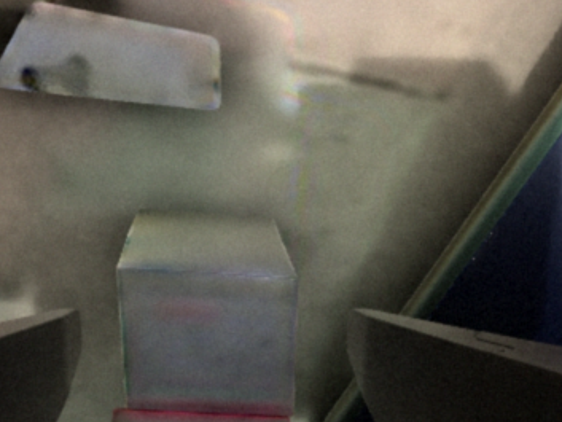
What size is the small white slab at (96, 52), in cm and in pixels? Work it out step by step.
Real size ≈ 4.8 cm
Edge pixels: (8, 43), (219, 66)
Apparent size = √((219 − 8)² + (66 − 43)²) = 212 px
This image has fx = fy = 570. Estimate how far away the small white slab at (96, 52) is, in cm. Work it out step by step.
Depth = focal length × real size / apparent size = 570 × 4.8 / 212 = 12.9 cm
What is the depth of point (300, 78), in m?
0.148
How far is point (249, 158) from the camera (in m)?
0.153
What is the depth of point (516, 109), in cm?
15.0
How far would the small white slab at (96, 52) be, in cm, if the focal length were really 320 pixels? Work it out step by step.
Depth = focal length × real size / apparent size = 320 × 4.8 / 212 = 7.2 cm
